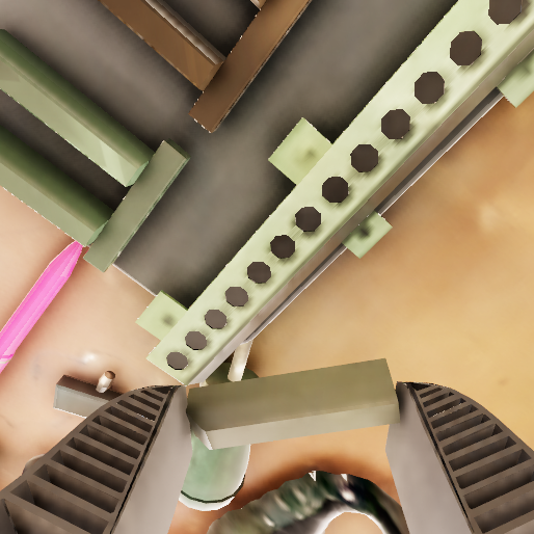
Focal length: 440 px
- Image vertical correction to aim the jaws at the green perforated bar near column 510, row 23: up
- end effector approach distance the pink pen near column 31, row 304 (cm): 6
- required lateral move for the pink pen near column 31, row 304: left
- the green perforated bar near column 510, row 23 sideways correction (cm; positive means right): 5
